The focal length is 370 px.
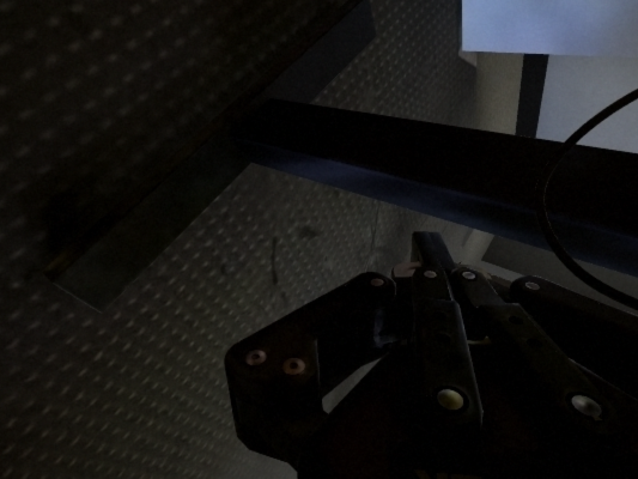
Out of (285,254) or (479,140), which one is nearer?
(479,140)

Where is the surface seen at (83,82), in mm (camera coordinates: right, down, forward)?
(-255, -171, 418)

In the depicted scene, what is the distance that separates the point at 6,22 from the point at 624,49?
1123 millimetres

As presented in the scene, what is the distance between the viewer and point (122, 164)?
1.562ft

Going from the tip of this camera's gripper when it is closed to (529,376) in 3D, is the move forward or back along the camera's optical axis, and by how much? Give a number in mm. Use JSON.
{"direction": "back", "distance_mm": 92}

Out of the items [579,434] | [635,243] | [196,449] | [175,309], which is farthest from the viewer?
[196,449]

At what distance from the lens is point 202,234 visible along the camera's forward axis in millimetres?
601

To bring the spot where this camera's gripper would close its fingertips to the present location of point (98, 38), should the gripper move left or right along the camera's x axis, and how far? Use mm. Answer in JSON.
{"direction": "left", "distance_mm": 286}

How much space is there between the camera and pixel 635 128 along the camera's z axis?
1.509 metres

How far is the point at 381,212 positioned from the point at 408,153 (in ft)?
2.245

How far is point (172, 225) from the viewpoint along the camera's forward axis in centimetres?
46.6

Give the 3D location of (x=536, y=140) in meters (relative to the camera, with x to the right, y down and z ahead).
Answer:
(0.190, -0.086, 0.313)

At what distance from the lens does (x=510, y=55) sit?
1.445 metres

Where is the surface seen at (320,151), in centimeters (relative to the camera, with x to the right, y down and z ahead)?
(0.2, -9.5, 40.1)

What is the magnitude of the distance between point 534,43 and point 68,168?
106.2 centimetres

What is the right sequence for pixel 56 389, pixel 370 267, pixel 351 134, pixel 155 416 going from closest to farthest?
1. pixel 351 134
2. pixel 56 389
3. pixel 155 416
4. pixel 370 267

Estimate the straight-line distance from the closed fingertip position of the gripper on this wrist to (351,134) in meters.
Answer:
0.263

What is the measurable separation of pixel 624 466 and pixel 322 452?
5.4 cm

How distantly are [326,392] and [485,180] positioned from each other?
10.09 inches

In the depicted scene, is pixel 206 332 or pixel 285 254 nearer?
pixel 206 332

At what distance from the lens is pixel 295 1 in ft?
1.935

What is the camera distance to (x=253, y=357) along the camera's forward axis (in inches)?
3.54

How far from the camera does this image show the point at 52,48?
389 millimetres

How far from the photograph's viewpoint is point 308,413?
85mm

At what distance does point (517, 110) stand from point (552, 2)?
1024 millimetres

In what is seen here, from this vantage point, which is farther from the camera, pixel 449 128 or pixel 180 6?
pixel 180 6

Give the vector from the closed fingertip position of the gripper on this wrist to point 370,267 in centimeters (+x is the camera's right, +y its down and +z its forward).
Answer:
(10.6, 7.8, 92.3)
